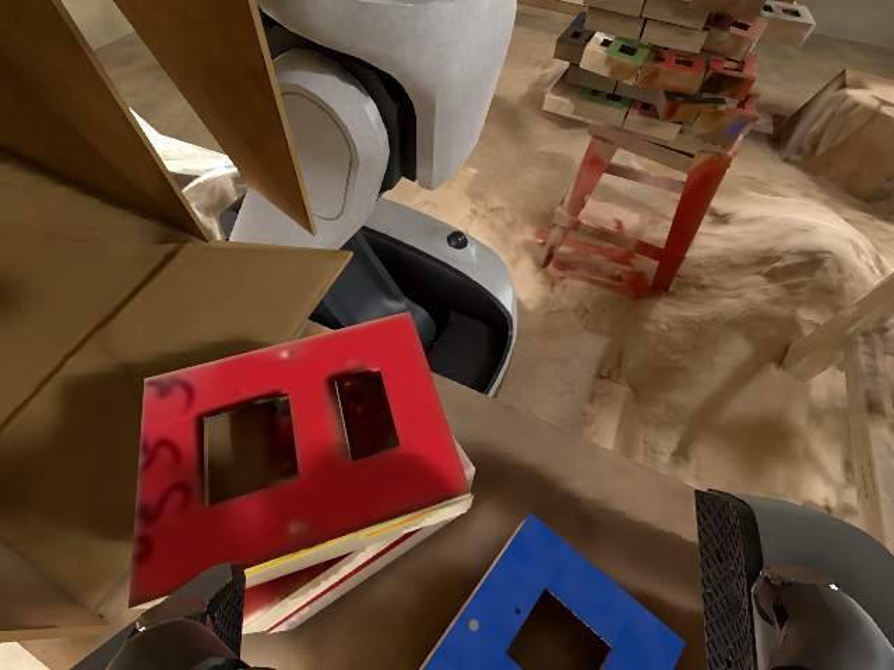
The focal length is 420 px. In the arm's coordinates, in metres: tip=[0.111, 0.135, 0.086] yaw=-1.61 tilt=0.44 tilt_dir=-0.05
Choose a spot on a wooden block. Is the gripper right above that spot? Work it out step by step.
Wooden block: at (305, 609)
Spot straight below the gripper: (455, 590)
Offset right in the picture ≈ -0.071 m
Offset up in the picture ≈ -0.009 m
Picture right, in the arm's axes = (cos(yaw), sin(yaw)) = (cos(-1.61), sin(-1.61)) = (-0.039, -0.999)
Picture up, in the arm's axes = (-sin(yaw), cos(yaw)) = (0.999, -0.039)
Move = offset right × picture right + offset up × picture up = -0.071 × (-0.039, -0.999) + (-0.009) × (0.999, -0.039) = (-0.006, 0.071) m
Target = tip + move = (0.111, 0.135) + (-0.006, 0.071) = (0.105, 0.206) m
Length of the move = √((-0.006)² + 0.071²) = 0.071 m
Lined up (within 0.02 m)? 0.071 ≥ 0.02, so no
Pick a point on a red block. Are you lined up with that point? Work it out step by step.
Red block: at (240, 468)
Spot straight below the gripper: (455, 590)
Offset right in the picture ≈ -0.096 m
Offset up in the picture ≈ 0.043 m
Picture right, in the arm's axes = (cos(yaw), sin(yaw)) = (cos(-1.61), sin(-1.61)) = (-0.039, -0.999)
Picture up, in the arm's axes = (-sin(yaw), cos(yaw)) = (0.999, -0.039)
Move = offset right × picture right + offset up × picture up = -0.096 × (-0.039, -0.999) + 0.043 × (0.999, -0.039) = (0.047, 0.094) m
Target = tip + move = (0.111, 0.135) + (0.047, 0.094) = (0.158, 0.229) m
Length of the move = √(0.047² + 0.094²) = 0.105 m
Lined up (within 0.02 m)? 0.105 ≥ 0.02, so no
